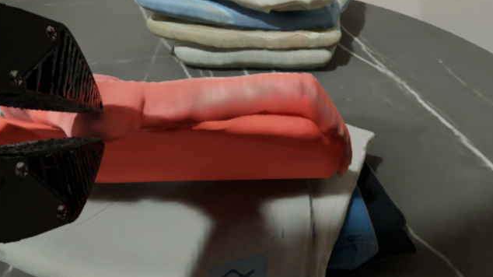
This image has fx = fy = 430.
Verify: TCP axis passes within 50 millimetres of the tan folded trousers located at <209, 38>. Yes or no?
no
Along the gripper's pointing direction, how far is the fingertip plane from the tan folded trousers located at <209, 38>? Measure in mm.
roughly 403 millimetres
